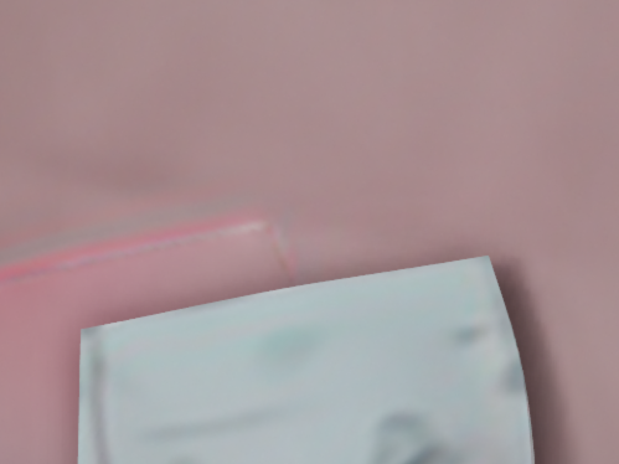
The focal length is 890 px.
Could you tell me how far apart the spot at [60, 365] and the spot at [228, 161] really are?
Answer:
46 millimetres
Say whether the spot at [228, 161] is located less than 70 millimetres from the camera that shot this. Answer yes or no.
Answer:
no
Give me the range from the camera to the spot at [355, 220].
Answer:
155 millimetres
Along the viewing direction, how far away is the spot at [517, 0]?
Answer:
157 millimetres
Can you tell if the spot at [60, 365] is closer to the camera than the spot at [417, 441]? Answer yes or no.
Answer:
no
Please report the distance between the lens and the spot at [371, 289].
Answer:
140 millimetres
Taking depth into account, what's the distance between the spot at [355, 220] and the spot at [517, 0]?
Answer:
48 millimetres
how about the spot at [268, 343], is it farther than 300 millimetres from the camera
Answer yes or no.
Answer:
no
